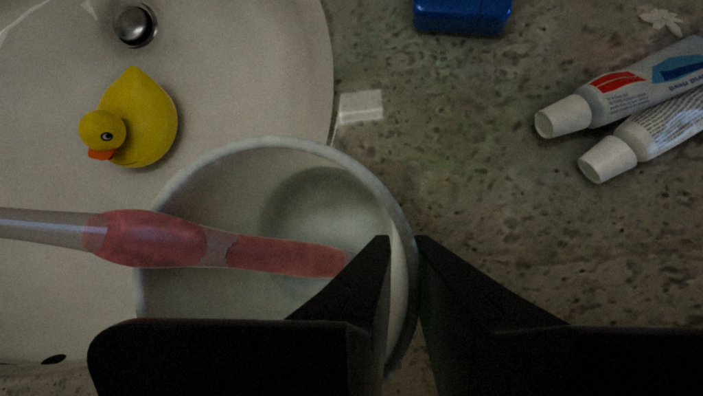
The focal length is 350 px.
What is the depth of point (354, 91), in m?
0.205
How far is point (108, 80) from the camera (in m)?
0.355
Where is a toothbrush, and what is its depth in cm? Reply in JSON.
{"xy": [112, 238], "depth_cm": 7.7}
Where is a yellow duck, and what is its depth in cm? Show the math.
Location: (140, 109)
Endpoints: (102, 160), (163, 89)
Span in the image = sqrt((163 - 102)^2 + (160 - 89)^2) = 94 px
True span ≈ 8.1 cm
Distance from the camera = focal length * true span / span in the image = 350 * 8.1 / 94 = 30.2 cm
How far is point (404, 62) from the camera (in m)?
0.203
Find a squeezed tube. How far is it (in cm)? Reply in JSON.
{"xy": [687, 64], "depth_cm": 17.7}
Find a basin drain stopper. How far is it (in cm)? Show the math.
Location: (125, 29)
Endpoints: (112, 23), (147, 23)
Span in the image = 147 - 112 = 35 px
True span ≈ 3.5 cm
Distance from the camera = focal length * true span / span in the image = 350 * 3.5 / 35 = 35.0 cm
